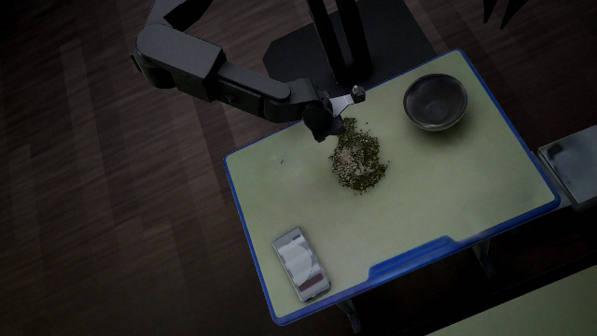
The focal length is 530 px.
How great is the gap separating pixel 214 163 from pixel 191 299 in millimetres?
585

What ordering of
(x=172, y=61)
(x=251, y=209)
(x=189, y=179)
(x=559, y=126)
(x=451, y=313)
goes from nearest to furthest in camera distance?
(x=172, y=61)
(x=251, y=209)
(x=451, y=313)
(x=559, y=126)
(x=189, y=179)

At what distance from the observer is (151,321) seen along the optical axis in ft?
6.905

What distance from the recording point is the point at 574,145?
1803 mm

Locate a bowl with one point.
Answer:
(440,105)

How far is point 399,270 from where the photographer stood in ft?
3.733

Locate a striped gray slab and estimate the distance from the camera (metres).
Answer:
(309, 292), 1.162 metres

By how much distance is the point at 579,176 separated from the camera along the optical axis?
69.11 inches

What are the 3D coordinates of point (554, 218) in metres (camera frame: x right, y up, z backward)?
(0.876, -0.174, -1.816)

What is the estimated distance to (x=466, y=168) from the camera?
3.899 ft

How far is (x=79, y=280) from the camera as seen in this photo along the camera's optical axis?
7.449ft

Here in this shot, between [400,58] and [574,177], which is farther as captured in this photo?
[400,58]

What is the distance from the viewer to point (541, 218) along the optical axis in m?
1.771

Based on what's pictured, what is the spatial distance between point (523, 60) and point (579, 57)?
0.662ft

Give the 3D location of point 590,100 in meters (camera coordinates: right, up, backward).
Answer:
(1.095, 0.253, -1.987)

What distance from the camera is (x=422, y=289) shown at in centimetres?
187.5

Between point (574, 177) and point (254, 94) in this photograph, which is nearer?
point (254, 94)

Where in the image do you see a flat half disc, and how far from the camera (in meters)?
(301, 259), 1.195 meters

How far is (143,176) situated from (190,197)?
0.277 m

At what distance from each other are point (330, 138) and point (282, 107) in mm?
312
